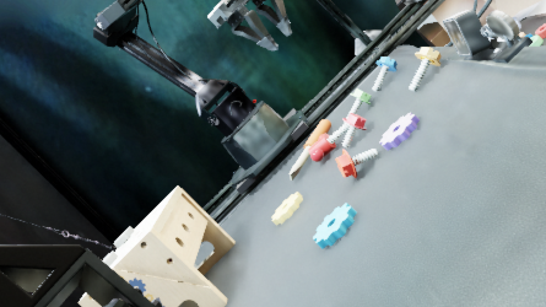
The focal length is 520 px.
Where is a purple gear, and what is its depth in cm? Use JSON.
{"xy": [393, 133], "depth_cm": 60.2}
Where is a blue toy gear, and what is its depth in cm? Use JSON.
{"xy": [329, 236], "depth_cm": 51.4}
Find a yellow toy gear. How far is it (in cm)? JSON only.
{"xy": [285, 213], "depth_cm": 69.9}
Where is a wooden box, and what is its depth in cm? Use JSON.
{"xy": [179, 236], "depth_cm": 68.6}
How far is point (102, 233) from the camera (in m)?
1.24
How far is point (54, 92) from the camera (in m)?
1.24
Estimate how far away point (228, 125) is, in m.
1.05
